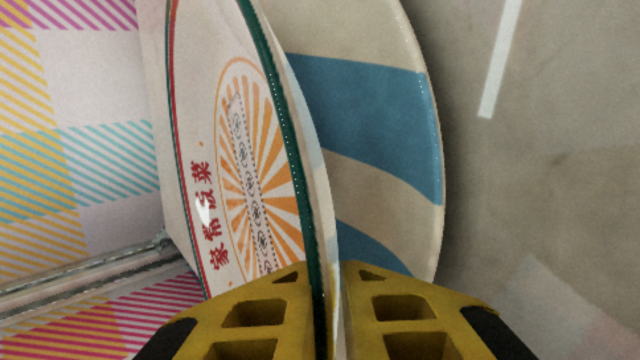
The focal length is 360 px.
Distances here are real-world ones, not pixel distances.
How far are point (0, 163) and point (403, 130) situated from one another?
15.27 inches

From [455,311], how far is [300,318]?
0.090 ft

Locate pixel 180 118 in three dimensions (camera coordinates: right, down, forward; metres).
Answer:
(-0.085, -0.038, 0.226)

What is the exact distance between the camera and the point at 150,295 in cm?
41.6

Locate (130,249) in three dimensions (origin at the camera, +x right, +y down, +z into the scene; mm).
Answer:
(-221, 82, 436)

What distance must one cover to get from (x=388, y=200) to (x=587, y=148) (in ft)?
0.20

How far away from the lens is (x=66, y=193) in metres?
0.38

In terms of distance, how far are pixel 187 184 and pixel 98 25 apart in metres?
0.21

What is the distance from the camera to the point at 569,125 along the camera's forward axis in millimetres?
81

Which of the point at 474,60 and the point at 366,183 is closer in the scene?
the point at 474,60

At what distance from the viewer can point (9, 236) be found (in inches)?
14.37

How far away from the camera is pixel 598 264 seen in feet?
0.27

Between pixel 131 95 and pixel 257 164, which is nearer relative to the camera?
pixel 257 164

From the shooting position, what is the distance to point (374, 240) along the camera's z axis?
0.14 meters

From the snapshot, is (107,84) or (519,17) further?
(107,84)

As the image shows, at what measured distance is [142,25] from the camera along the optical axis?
0.33 meters

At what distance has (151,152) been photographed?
0.41m
